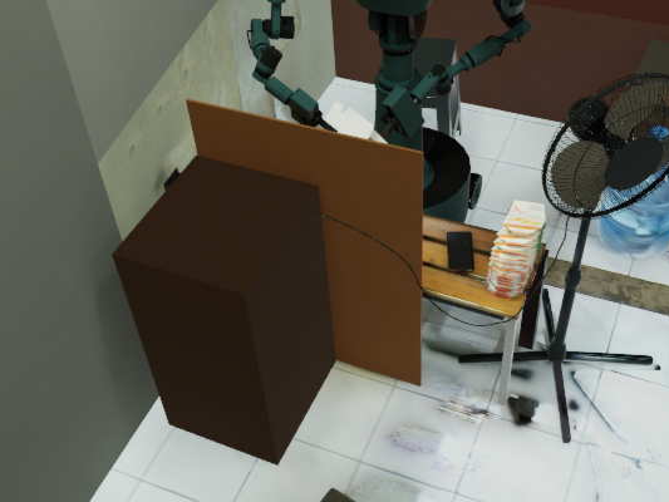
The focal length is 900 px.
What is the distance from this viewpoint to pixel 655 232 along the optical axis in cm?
318.1

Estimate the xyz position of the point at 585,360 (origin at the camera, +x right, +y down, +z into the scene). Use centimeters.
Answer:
(81.6, 35.7, 293.0)

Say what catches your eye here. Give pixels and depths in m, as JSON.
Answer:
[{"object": "black phone", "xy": [466, 257], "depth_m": 2.691}, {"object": "takeaway meal boxes", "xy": [531, 224], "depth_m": 2.518}]

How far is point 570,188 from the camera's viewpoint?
7.151 ft

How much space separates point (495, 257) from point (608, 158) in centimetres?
50.2

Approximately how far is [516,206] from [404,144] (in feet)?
1.891

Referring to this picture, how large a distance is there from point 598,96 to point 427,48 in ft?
4.945

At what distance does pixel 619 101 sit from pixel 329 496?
114.3cm

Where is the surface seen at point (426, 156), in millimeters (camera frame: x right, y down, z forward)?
(339, -350, 3322)

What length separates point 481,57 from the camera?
2.738m

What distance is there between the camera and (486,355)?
2.958 m

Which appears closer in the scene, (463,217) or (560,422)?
(560,422)

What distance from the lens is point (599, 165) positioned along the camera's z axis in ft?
7.022

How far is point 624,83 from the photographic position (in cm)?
206.3

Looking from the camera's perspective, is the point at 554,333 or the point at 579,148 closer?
the point at 579,148

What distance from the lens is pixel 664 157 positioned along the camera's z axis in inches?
90.05

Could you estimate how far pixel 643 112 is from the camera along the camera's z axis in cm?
217.5

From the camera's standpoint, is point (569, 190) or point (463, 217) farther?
point (463, 217)
